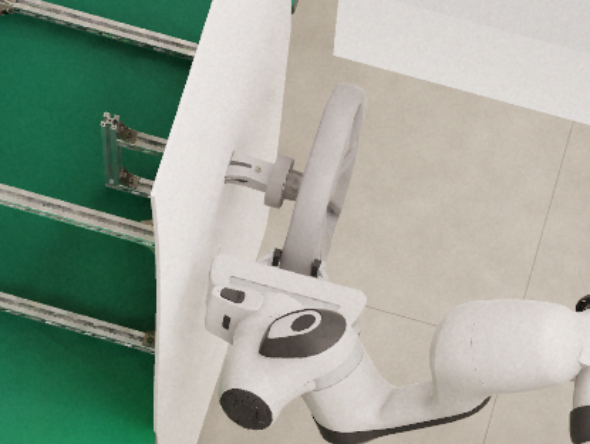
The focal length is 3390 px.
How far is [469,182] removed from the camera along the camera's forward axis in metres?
5.51

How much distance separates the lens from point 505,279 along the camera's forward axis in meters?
5.46

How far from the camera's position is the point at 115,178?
179.16 inches

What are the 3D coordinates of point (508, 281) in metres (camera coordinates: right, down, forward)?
(0.343, 0.095, 5.458)

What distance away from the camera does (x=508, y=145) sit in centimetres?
553.9

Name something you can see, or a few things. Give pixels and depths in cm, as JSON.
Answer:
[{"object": "gray wheel", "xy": [324, 185], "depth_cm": 426.5}]

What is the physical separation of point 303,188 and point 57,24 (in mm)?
576

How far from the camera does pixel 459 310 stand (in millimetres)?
3946

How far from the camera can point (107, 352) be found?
4515 millimetres

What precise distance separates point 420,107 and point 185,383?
1.03 meters

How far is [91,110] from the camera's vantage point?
15.197 feet

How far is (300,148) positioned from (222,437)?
1.665 ft

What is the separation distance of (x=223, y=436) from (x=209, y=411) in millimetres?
46

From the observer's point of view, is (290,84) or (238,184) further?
(290,84)

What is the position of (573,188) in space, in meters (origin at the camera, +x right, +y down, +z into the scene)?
(0.453, -0.054, 5.516)

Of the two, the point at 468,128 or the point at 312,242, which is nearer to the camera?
the point at 312,242

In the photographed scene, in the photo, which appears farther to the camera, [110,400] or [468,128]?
[468,128]

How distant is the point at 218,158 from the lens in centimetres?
424.2
